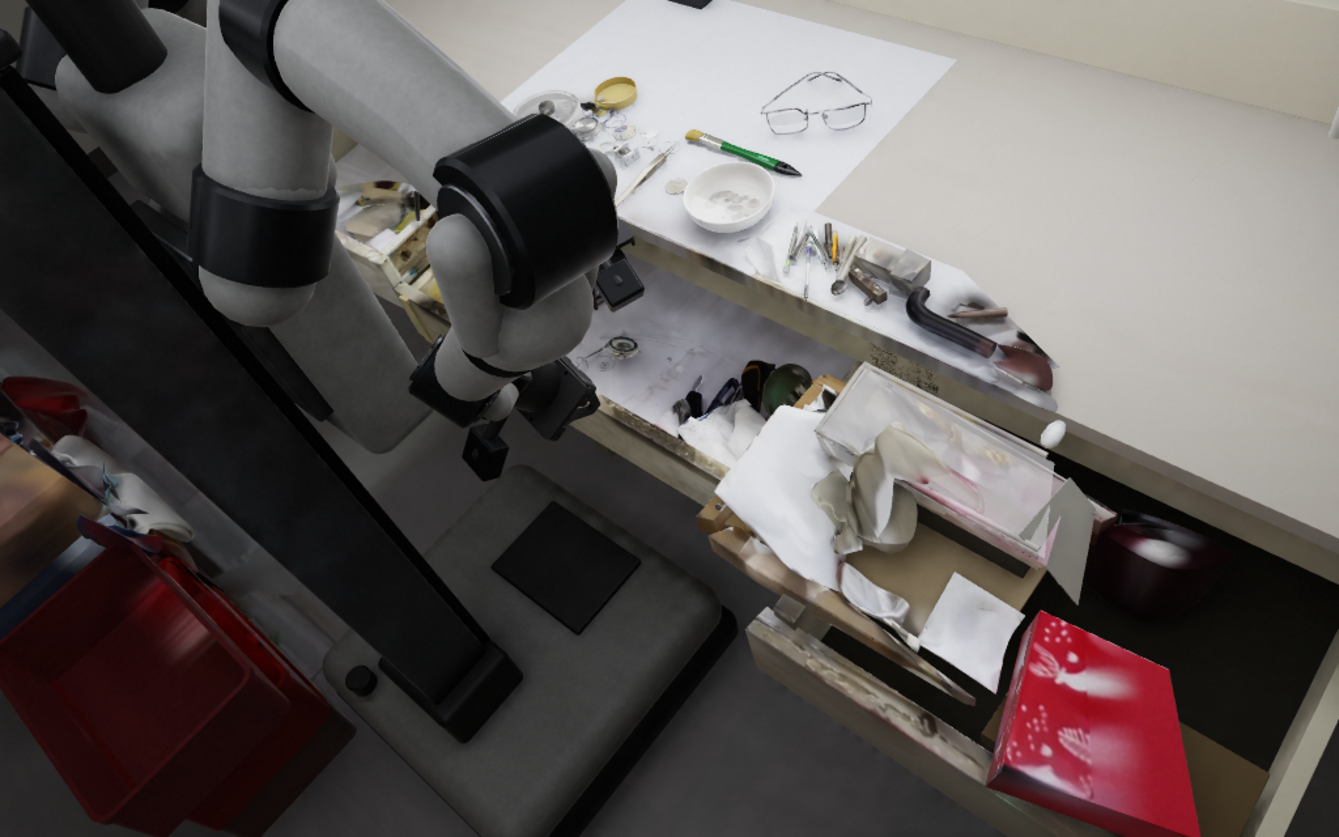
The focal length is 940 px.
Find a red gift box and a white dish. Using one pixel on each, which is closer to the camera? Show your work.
Red gift box: at (1093, 760), depth ≈ 69.8 cm
White dish: at (744, 196), depth ≈ 108.1 cm
Depths: 69.8 < 108.1
Closer to the camera: red gift box
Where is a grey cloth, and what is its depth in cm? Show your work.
Position in the image: (866, 509)
Edges: (867, 451), (913, 536)
Span in the image = √((913 - 867)² + (536 - 451)²) = 97 px
True span ≈ 8.5 cm
Distance from the camera = focal length × true span / span in the image = 940 × 8.5 / 97 = 82.4 cm
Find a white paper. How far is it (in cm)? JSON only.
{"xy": [765, 506], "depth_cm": 88.8}
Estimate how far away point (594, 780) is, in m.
1.361
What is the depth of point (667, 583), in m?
1.429
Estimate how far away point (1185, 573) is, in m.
0.805
